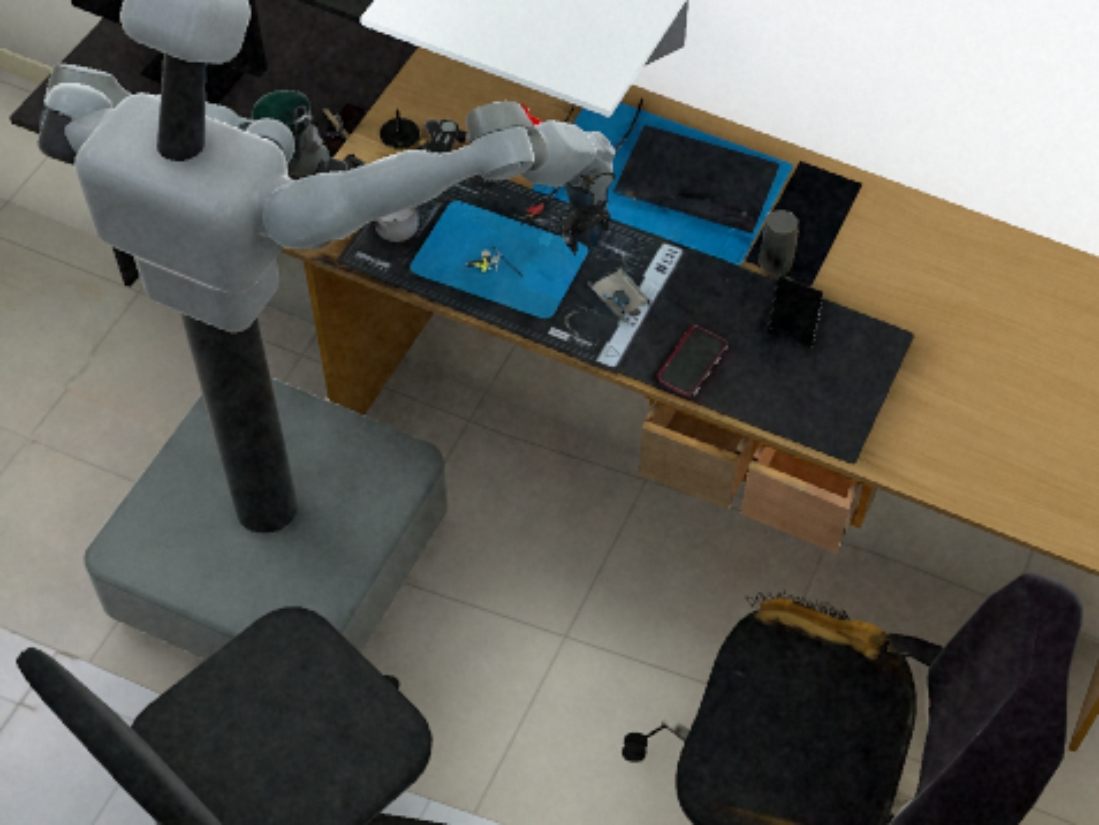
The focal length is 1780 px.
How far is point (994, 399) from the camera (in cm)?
339.4
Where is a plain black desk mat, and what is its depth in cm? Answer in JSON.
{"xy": [812, 411], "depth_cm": 333.8}
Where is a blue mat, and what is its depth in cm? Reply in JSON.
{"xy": [542, 252], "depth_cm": 350.0}
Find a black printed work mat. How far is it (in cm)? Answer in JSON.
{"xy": [374, 252], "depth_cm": 346.8}
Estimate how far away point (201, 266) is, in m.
2.898
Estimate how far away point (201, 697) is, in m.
3.289
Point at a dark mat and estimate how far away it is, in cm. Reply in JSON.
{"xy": [657, 167], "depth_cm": 365.2}
